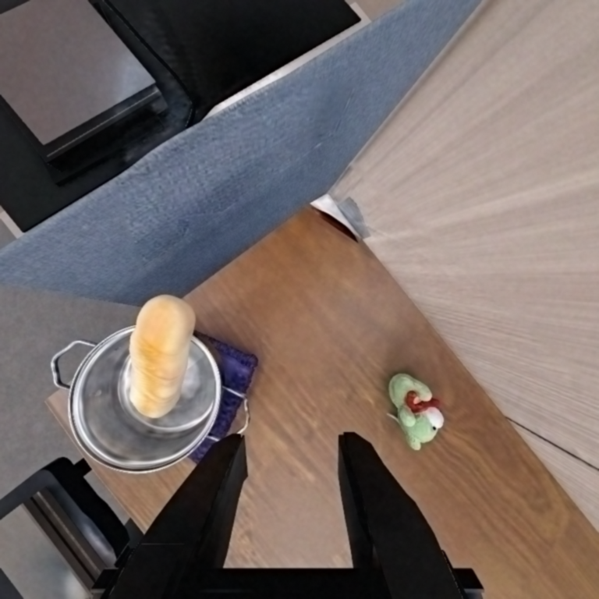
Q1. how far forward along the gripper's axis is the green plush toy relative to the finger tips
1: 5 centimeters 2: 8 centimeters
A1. 2

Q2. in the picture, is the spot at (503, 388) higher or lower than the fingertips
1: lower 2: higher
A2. 2

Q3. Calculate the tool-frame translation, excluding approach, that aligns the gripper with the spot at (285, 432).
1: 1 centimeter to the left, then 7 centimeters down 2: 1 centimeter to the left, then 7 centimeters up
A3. 1

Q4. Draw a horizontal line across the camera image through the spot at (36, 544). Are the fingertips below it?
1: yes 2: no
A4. 2

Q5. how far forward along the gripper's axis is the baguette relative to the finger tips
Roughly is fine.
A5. 3 centimeters

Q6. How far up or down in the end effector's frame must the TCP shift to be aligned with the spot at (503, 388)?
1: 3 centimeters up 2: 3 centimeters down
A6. 2

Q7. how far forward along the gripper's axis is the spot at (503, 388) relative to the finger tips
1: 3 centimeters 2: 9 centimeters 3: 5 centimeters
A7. 2

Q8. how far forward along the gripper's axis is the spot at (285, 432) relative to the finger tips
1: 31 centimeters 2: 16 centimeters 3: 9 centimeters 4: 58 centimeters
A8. 3

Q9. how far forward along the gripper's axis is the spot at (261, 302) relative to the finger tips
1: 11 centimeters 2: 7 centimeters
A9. 1

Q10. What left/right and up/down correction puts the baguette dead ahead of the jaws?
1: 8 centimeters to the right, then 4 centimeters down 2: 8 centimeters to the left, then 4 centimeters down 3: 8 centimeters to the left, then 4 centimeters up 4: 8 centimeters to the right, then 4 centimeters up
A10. 3

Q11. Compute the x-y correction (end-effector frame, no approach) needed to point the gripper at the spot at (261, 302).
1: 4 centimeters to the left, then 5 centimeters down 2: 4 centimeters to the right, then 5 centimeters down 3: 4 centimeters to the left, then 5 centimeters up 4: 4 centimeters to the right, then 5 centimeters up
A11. 3

